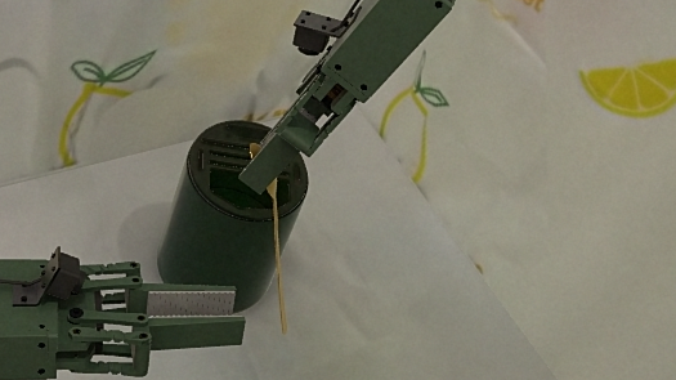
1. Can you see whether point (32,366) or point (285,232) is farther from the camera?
point (285,232)
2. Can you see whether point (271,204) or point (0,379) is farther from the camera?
point (271,204)
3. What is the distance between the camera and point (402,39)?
approx. 604 mm
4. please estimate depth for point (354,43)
approx. 612 mm
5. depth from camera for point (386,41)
approx. 607 mm
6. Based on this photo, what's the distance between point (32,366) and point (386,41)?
approx. 327 mm
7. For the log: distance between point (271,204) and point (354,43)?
approx. 564 mm
